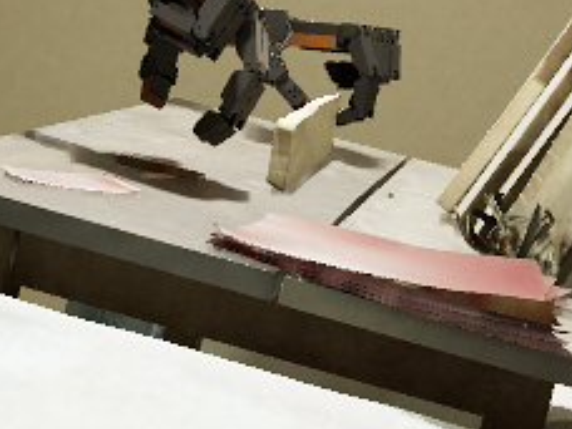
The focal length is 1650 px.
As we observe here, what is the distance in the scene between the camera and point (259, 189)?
1.753 metres

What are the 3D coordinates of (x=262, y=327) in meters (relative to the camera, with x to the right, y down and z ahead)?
(-0.020, 0.096, 1.404)

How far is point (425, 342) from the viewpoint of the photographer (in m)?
1.311

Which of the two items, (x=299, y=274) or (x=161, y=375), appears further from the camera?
(x=299, y=274)

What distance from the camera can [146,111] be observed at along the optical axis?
2192 millimetres

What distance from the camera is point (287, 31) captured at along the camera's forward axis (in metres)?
2.143

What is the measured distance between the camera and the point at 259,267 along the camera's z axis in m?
1.340

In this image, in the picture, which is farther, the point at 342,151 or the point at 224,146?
the point at 342,151

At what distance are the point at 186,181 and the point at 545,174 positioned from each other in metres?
0.362

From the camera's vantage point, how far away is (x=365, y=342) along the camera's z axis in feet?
4.559

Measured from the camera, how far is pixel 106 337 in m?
1.287

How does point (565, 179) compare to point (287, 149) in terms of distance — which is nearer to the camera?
point (565, 179)

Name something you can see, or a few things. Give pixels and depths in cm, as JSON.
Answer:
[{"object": "sandpaper sheet", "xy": [492, 279], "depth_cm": 145.2}, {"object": "pale wooden strip", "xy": [297, 159], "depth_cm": 182.3}]

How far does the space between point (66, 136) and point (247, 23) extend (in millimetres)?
270

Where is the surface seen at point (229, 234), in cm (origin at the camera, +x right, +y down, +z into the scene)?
(-4.7, 1.7, 137.6)

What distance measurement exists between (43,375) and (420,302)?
0.309 meters

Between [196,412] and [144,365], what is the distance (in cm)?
9.7

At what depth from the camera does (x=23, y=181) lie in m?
1.465
